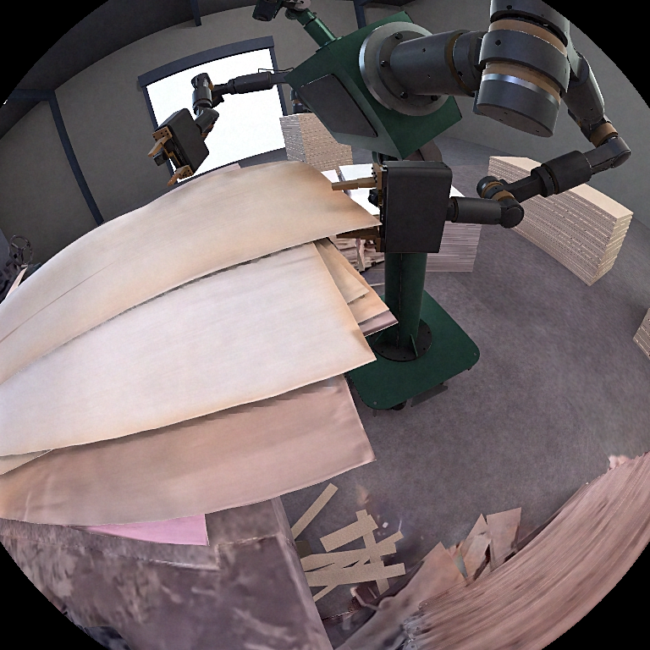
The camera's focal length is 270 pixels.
Operator: I'd like to know the distance between the peach-tan veneer sheet at pixel (371, 306) and the white veneer sheet at pixel (227, 349). Write numbers in words.
Robot: One hundred thirty-seven millimetres
Operator: From this vantage point, how far off is the peach-tan veneer sheet at pixel (371, 306)? Write numbers in words.
Robot: Two hundred forty-seven millimetres
Operator: Looking at this photo, would you say the tan veneer sheet at pixel (146, 250) is nearer to the camera than the white veneer sheet at pixel (227, 349)? Return a boolean.
Robot: False
Operator: need distance the spot at pixel (185, 360) to the tan veneer sheet at pixel (146, 250)
Write numbers in words.
Robot: Two hundred fifty-six millimetres
Operator: Estimate depth: the spot at pixel (206, 180). Write numbers in words.
Robot: Five hundred sixty-six millimetres
Operator: depth check: the spot at pixel (438, 315) beyond the spot at pixel (185, 360)? Return a boolean.
Robot: True
Operator: Is the spot at pixel (115, 525) more in the foreground than the spot at pixel (535, 184)? Return a boolean.
Robot: True
Operator: What is the distance between the spot at pixel (535, 184) and the spot at pixel (399, 390), measured point to point? Write numbers in words.
Robot: Seven hundred twenty-two millimetres
